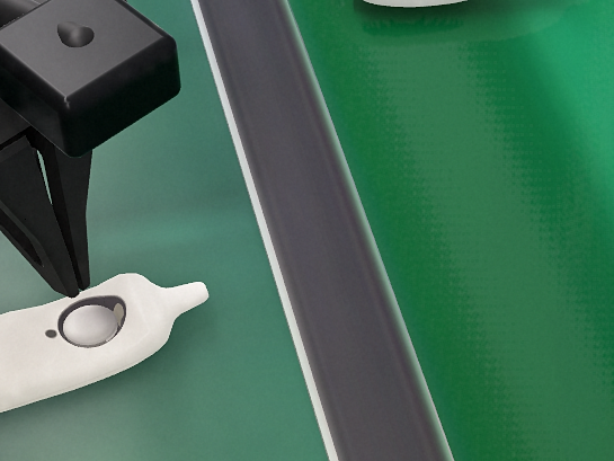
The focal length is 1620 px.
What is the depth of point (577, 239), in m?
0.642
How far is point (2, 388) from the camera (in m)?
0.573
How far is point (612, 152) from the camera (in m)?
0.671
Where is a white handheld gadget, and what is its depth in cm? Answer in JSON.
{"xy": [43, 360], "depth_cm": 57.9}
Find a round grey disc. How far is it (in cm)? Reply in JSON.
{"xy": [89, 319], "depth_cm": 59.4}
